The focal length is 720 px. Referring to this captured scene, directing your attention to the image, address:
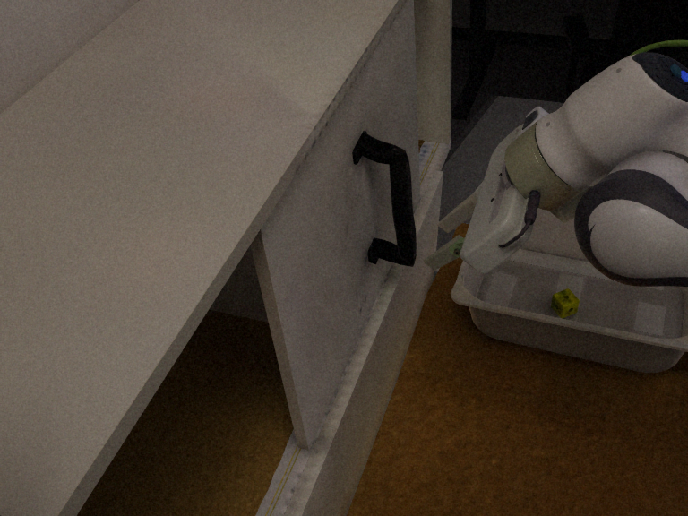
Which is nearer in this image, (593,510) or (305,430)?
(305,430)

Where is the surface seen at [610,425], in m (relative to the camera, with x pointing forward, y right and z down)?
(1.136, 0.418, 0.262)

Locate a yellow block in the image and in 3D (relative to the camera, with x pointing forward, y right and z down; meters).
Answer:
(570, 304), at (1.271, 0.397, 0.081)

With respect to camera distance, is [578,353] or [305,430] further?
[578,353]

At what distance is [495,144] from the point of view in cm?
201.9

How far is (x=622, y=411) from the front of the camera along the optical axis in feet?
3.776

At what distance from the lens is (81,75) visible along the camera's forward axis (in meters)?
0.824

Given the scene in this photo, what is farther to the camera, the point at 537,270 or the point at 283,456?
the point at 537,270

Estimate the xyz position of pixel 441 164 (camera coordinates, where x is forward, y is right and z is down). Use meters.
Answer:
(1.280, 0.172, -0.165)

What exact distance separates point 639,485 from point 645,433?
92 millimetres

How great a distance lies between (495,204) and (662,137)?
0.184m

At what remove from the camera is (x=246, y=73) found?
79.0 cm

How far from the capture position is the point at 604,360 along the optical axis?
1.208 meters

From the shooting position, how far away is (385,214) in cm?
102.2

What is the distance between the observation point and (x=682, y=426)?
1.122 meters

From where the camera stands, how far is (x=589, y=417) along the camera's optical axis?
1.150 metres

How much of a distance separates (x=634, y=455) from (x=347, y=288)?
540 millimetres

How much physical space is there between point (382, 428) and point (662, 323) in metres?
0.526
